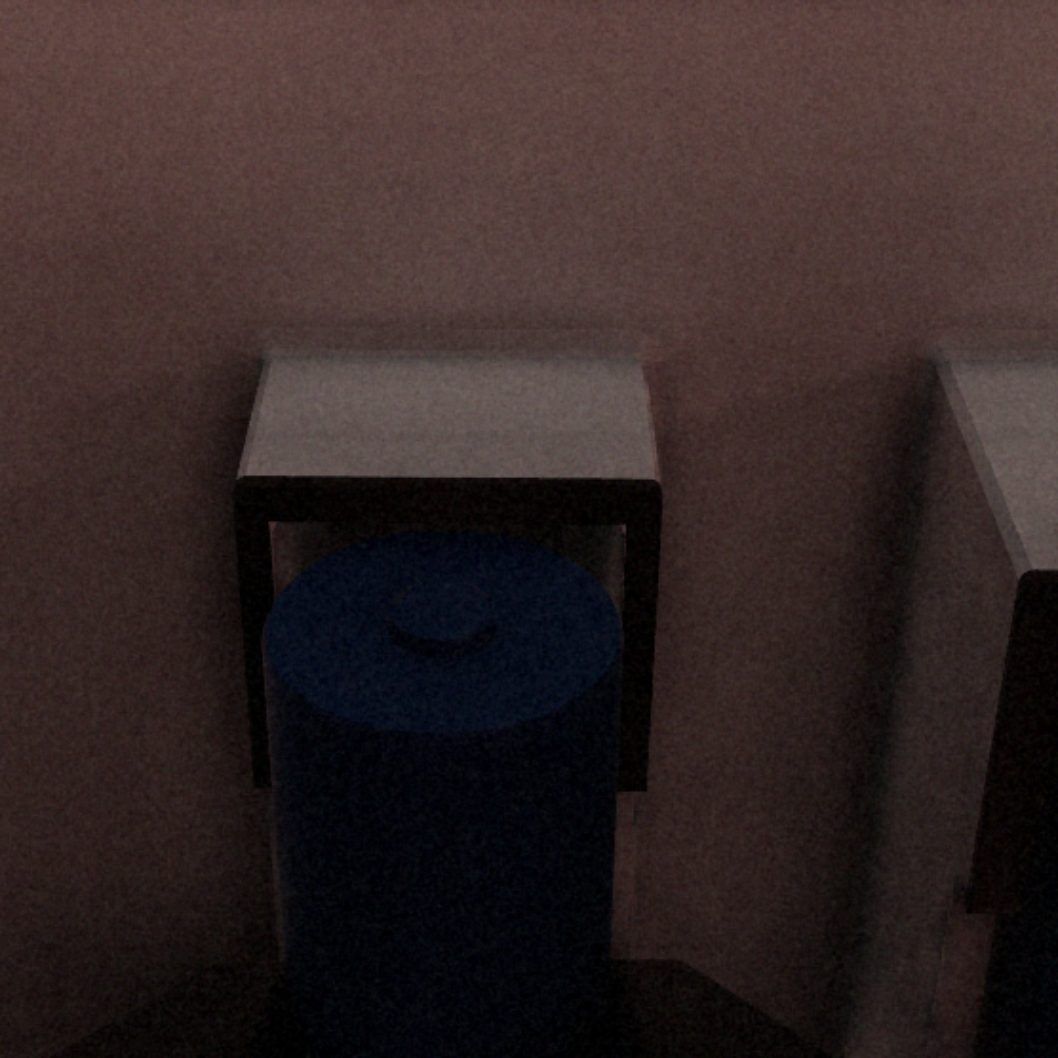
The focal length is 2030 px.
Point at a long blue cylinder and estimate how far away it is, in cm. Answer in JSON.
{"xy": [461, 705], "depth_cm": 7.8}
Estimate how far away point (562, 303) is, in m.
0.096
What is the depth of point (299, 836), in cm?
8.2
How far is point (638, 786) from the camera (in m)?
0.095
